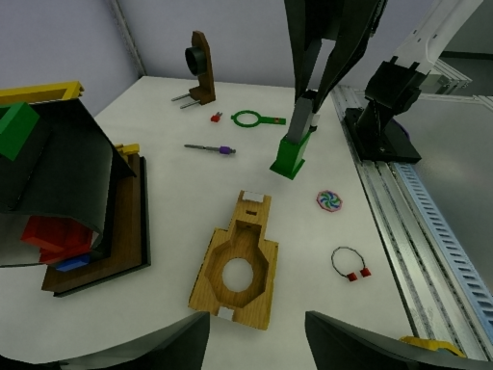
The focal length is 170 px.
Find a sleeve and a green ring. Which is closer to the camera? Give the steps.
Sleeve: pixel (291, 160), depth ~ 27.2 cm
Green ring: pixel (260, 119), depth ~ 49.9 cm
Compare the depths: 27.2 < 49.9
Closer to the camera: sleeve
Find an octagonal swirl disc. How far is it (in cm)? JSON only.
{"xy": [333, 201], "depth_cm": 33.6}
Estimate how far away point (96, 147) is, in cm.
22.0
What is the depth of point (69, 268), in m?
0.20
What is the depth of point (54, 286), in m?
0.21
